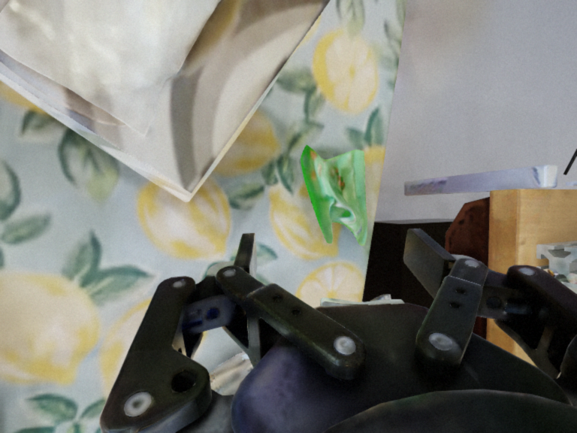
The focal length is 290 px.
Guess how far the green snack packet near (342, 201) is from the lens.
(1) 21 inches
(2) 10 inches
(3) 4 inches
-> (2) 10 inches
Is point (146, 186) nearer the camera than point (192, 372) is?
(1) No
(2) Yes
-> (1) No
Quick one: how much further out is point (493, 210) than point (23, 161)?
(1) 9 inches
(2) 5 inches
(3) 15 inches
-> (2) 5 inches
